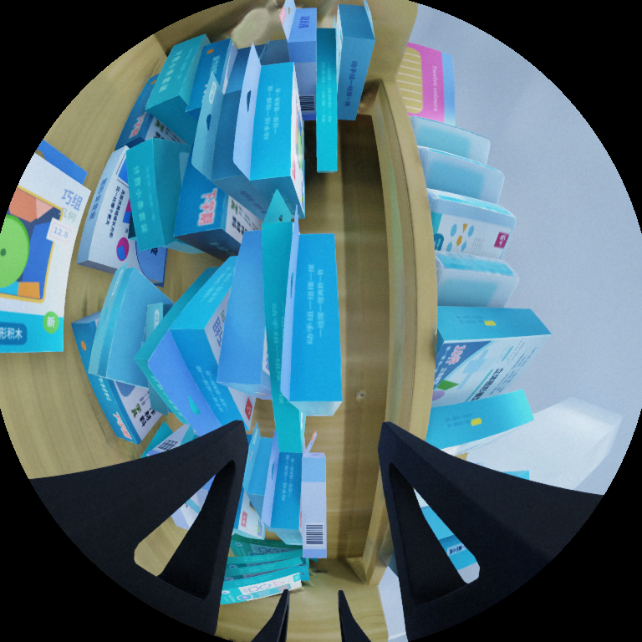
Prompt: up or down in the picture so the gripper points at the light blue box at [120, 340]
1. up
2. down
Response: 1

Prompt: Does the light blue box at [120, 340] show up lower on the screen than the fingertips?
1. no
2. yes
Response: 1

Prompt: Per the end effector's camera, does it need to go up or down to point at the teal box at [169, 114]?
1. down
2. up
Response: 2

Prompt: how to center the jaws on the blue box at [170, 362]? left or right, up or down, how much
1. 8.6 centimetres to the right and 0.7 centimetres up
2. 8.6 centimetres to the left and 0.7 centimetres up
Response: 2

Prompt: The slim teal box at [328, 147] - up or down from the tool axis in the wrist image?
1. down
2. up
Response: 2

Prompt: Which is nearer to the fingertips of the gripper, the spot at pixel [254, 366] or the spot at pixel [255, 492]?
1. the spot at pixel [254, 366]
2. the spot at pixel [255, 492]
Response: 1

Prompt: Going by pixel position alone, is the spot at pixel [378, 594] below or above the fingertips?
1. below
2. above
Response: 1

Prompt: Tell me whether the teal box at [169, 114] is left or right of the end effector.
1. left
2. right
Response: 1

